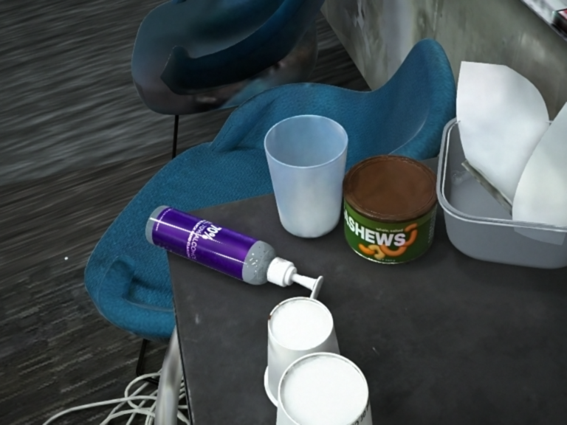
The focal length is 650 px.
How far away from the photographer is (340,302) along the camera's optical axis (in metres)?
0.687

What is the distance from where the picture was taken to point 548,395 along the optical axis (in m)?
0.595

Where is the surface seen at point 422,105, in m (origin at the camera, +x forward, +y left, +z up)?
(1.095, -0.234, 0.181)

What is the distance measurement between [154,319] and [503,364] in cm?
62.5

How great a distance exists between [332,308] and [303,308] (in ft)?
0.371

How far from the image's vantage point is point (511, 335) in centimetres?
64.4

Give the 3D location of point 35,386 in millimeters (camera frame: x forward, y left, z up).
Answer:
(1640, 626, -438)

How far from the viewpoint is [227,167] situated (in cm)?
153.9

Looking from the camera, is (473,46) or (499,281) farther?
(473,46)

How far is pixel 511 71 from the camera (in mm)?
717

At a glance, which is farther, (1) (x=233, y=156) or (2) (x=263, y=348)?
(1) (x=233, y=156)

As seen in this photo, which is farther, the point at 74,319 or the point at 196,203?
the point at 74,319

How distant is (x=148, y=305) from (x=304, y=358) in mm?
849

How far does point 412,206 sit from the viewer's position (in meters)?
0.680

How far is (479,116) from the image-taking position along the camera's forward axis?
0.739 meters

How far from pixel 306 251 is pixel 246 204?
10.8 centimetres

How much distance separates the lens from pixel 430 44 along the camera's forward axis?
3.762ft
